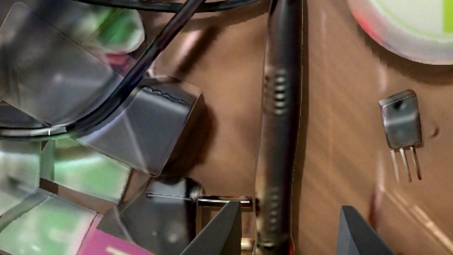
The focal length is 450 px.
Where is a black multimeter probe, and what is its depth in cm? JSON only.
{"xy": [280, 137], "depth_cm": 13.5}
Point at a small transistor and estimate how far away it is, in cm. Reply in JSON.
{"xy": [408, 129], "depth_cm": 14.1}
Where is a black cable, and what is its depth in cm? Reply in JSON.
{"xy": [166, 36], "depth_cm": 12.1}
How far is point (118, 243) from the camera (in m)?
0.16
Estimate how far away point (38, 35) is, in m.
0.12
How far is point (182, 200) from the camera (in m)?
0.14
